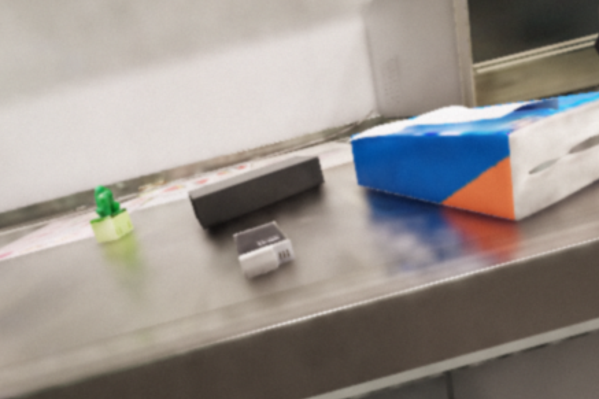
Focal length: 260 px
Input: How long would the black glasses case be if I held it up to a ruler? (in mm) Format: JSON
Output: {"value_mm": 154}
